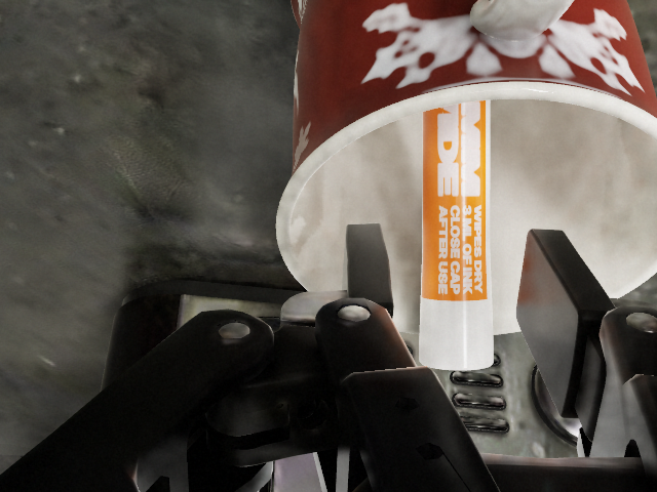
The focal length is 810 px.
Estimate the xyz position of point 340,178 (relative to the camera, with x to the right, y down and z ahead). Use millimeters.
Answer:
(3, -19, 229)

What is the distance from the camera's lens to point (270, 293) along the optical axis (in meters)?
0.366

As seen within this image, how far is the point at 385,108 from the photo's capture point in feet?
0.504

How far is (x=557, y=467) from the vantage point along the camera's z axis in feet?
0.323

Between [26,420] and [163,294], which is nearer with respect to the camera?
[163,294]

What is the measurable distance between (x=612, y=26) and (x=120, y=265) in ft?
0.817

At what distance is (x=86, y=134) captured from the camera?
0.960 feet

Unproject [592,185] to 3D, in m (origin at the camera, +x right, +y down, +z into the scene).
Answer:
(0.070, -0.016, 0.219)

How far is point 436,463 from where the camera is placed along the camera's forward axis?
0.088m

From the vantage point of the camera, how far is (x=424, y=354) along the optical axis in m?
0.207

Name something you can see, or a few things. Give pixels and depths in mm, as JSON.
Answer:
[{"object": "marker", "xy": [443, 206], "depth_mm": 201}]

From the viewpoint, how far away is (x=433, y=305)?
204 mm

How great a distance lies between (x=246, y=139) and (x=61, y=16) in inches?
3.02

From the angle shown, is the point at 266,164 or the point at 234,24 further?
the point at 266,164

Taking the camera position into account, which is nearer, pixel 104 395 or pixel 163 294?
pixel 104 395

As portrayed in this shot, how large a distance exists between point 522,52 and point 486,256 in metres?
0.062

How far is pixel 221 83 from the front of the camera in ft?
0.892

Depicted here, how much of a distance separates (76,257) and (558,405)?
262 mm
